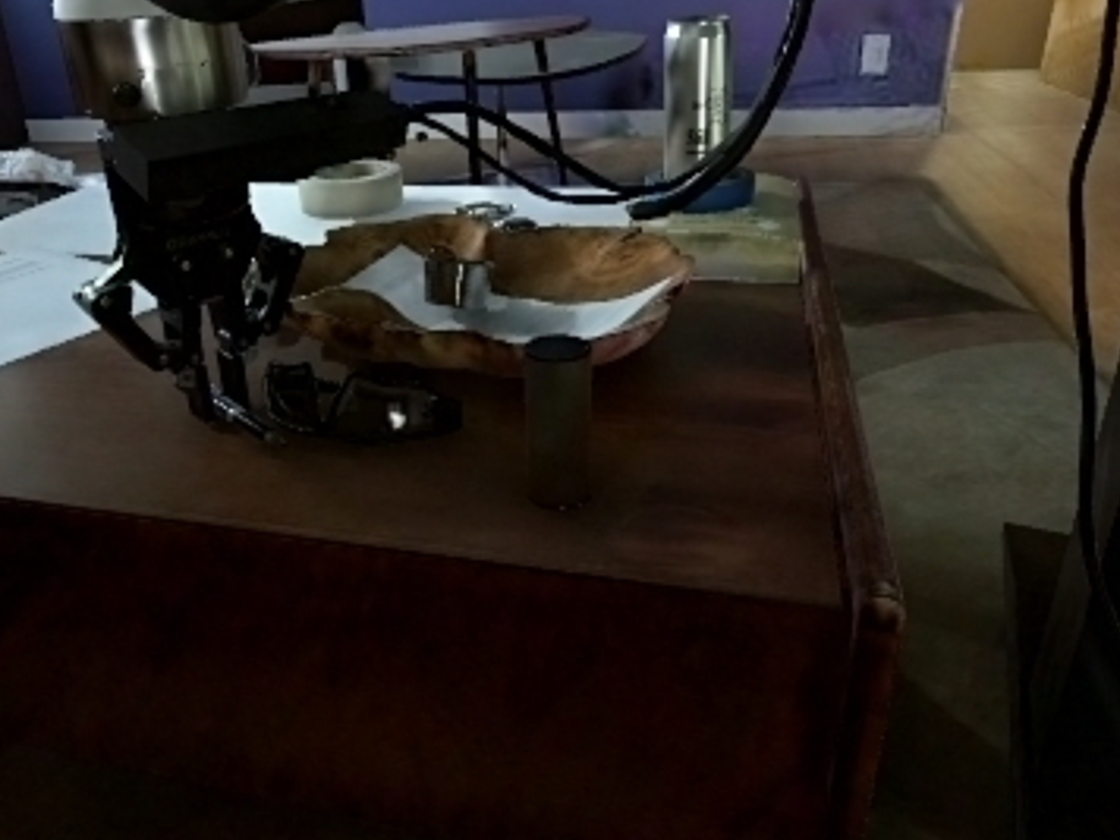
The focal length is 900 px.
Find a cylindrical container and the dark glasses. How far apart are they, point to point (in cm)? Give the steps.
Cylindrical container: pixel (571, 426), depth ≈ 42.3 cm
Dark glasses: pixel (375, 410), depth ≈ 50.6 cm
Gap across the image ≈ 9.9 cm
Depth gap = 50.6 - 42.3 = 8.3 cm
Distance = sqrt(gap across the image^2 + depth gap^2) = sqrt(9.9^2 + 8.3^2) = 12.9 cm
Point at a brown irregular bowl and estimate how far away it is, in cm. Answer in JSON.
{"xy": [533, 250], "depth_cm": 70.0}
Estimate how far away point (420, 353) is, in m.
0.564
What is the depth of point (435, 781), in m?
0.482
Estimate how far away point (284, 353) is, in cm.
64.0
